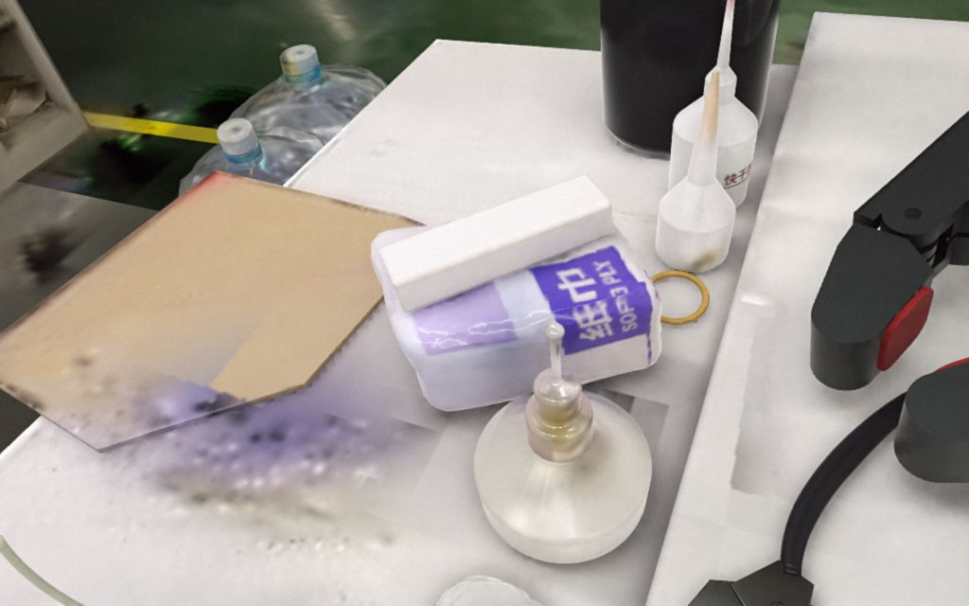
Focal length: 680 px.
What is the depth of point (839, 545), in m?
0.249
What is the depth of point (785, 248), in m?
0.357
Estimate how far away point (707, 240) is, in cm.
35.7
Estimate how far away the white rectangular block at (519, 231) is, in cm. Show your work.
Physical span: about 10.0 cm
Edges: (390, 281), (608, 198)
Apparent span = sqrt((608 - 390)^2 + (281 - 198)^2) = 233 px
Distance = focal length * physical span / apparent span = 680 * 10.0 / 233 = 29.2 cm
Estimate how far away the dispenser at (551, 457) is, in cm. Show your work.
Physical span: about 7.3 cm
Edges: (509, 402), (618, 545)
Apparent span = sqrt((618 - 509)^2 + (545 - 402)^2) = 180 px
Distance = focal length * physical span / apparent span = 680 * 7.3 / 180 = 27.6 cm
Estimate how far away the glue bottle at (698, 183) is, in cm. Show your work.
Physical span: about 10.2 cm
Edges: (690, 271), (709, 81)
Apparent span = sqrt((709 - 690)^2 + (271 - 81)^2) = 191 px
Distance = focal length * physical span / apparent span = 680 * 10.2 / 191 = 36.3 cm
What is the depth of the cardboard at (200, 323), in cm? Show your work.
Physical span: about 20.9 cm
Edges: (63, 428), (358, 204)
Apparent span = sqrt((358 - 63)^2 + (428 - 204)^2) = 370 px
Distance = focal length * physical span / apparent span = 680 * 20.9 / 370 = 38.4 cm
